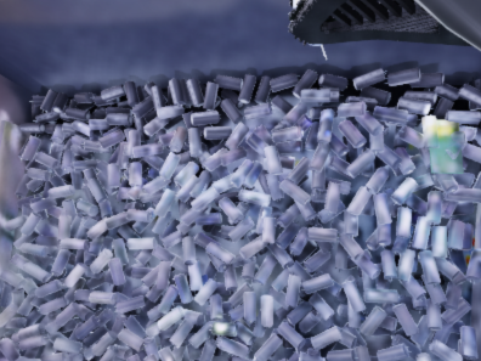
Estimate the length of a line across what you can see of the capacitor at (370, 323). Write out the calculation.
Actual size ~ 3.0 cm
Edge pixels: (363, 334), (382, 308)
Apparent size = sqrt((382 - 363)**2 + (334 - 308)**2) = 32 px
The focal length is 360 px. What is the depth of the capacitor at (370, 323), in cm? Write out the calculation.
Depth = focal length * actual size / apparent size = 360 * 3.0 / 32 = 33.8 cm
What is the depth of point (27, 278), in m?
0.438
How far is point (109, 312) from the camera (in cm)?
40.4
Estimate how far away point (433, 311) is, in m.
0.333
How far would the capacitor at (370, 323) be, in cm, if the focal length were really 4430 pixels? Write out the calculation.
Depth = focal length * actual size / apparent size = 4430 * 3.0 / 32 = 415.3 cm
